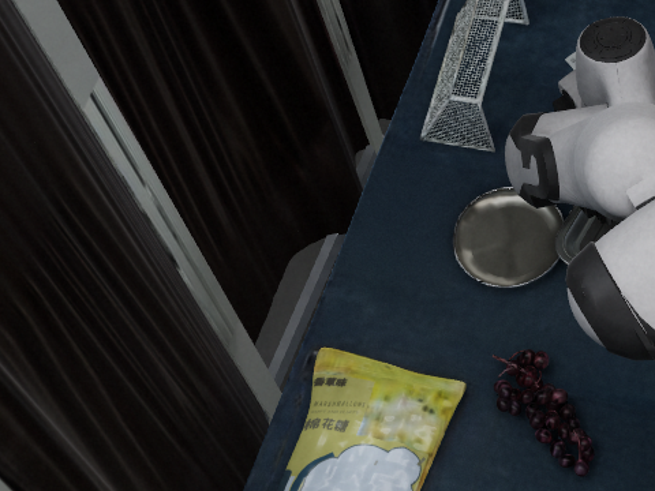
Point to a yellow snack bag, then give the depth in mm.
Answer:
(389, 412), 2125 mm

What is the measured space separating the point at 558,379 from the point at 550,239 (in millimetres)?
184

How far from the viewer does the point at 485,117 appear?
7.347ft

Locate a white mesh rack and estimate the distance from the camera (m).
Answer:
(448,85), 2.271 m

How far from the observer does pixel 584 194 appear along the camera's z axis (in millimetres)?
1640

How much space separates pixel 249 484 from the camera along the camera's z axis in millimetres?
2165

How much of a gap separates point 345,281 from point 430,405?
21.9 centimetres

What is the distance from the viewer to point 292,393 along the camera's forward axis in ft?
7.241

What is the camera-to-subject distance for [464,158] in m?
2.306

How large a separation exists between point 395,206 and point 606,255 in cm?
77.2

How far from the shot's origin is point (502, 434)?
2126mm

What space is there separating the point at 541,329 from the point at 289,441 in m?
0.324

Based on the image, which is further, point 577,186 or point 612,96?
point 612,96

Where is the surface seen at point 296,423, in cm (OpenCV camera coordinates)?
(-3.6, 21.1, 218.8)

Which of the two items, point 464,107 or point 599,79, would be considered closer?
point 599,79

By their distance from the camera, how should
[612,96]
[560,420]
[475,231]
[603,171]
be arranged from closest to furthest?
1. [603,171]
2. [612,96]
3. [560,420]
4. [475,231]

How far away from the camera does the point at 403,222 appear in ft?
7.487

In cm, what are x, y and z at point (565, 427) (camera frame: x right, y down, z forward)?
(26.8, 20.5, 208.2)

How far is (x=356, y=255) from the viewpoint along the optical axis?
2.275 m
